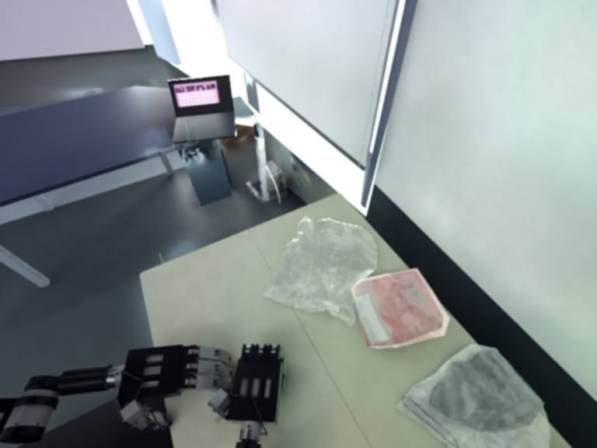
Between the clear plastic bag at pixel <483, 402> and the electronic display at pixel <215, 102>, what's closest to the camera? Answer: The clear plastic bag.
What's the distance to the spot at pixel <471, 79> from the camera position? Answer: About 0.782 m.
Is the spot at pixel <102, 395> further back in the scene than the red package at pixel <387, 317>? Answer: Yes.
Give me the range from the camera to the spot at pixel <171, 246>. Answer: About 1.974 m.
